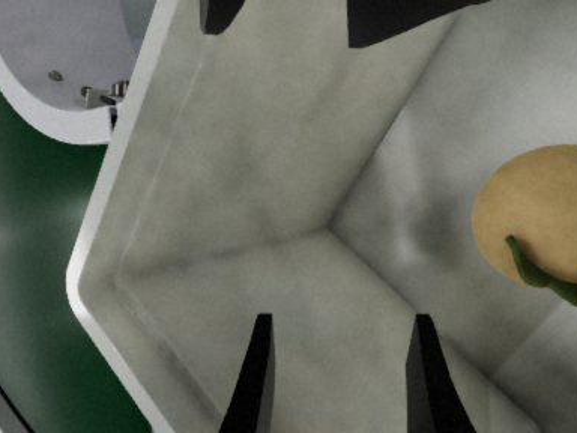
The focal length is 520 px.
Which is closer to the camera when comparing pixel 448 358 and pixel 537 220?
pixel 537 220

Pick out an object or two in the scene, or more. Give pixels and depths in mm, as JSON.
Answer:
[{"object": "tan plush toy", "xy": [517, 227], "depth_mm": 252}]

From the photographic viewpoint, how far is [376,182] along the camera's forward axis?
41.0 cm

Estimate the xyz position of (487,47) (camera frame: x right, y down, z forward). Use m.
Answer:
(0.135, -0.114, 0.344)

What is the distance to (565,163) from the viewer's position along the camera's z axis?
9.95 inches

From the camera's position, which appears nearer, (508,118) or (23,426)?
(508,118)

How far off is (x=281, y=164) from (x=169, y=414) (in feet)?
0.523

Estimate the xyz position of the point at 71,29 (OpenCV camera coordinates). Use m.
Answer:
(-0.340, -0.294, 0.827)

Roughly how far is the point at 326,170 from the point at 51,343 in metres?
0.615

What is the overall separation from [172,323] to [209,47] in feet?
0.475

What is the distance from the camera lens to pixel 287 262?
37.6cm

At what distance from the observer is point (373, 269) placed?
0.421m

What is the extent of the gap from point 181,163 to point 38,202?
0.596m

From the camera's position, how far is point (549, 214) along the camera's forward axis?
0.801 feet

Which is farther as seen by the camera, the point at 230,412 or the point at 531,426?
the point at 531,426

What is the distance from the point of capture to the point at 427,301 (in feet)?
1.295

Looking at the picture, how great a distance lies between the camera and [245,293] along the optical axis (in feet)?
1.074

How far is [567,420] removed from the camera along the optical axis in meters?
0.341
